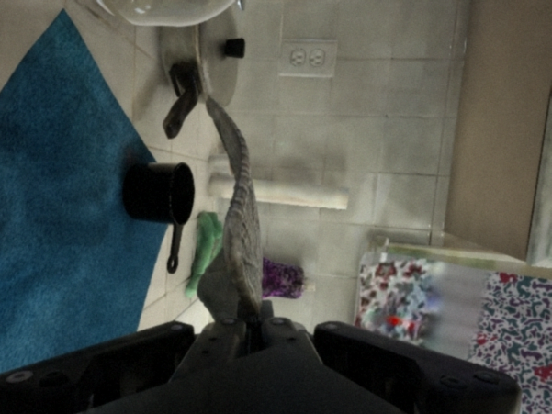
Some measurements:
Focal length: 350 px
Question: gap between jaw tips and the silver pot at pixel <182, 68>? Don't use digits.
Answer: Three hundred eighty-six millimetres

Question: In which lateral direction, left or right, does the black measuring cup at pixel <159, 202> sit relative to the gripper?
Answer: Left

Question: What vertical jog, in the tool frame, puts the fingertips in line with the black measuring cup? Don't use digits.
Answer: Sixty-five millimetres up

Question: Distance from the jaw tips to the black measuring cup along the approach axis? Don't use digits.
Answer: Two hundred fifteen millimetres

